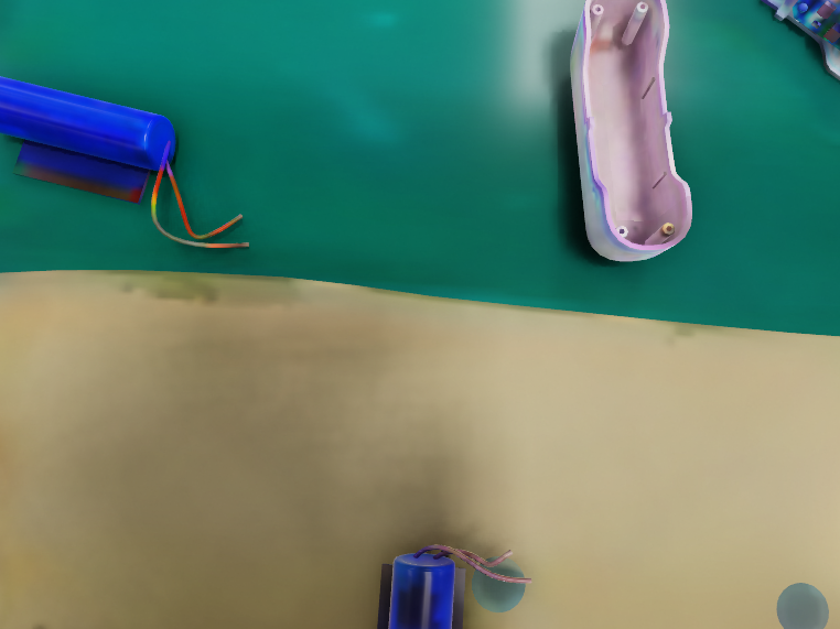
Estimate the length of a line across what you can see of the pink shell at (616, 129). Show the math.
True size: about 3.1 cm
Edges: (576, 134), (670, 124)
Size in pixels = sqrt((670 - 576)^2 + (134 - 124)^2) = 95 px
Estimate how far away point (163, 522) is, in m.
0.17
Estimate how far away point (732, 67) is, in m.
0.21
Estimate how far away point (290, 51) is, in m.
0.21
